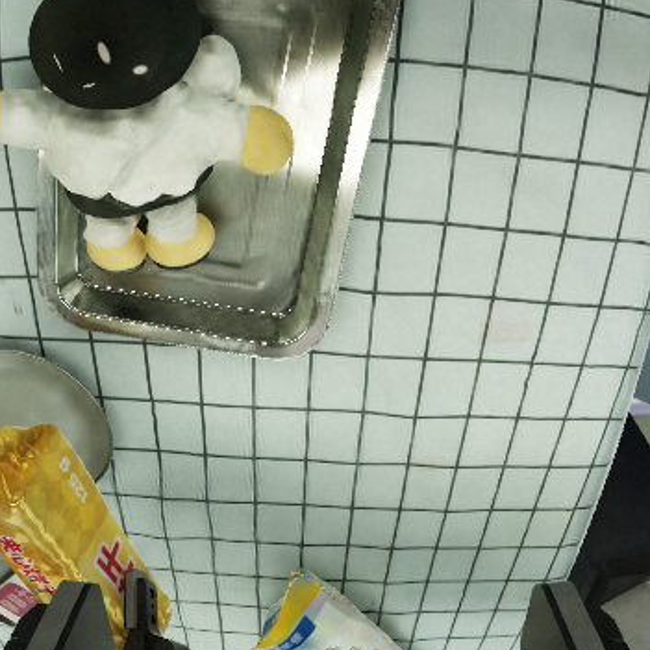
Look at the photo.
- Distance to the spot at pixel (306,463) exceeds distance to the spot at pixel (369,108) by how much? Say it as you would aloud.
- one hundred forty-two millimetres
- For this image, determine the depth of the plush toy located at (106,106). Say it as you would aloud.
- two hundred sixty-six millimetres
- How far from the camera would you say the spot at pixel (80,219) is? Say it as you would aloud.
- three hundred fifty-eight millimetres
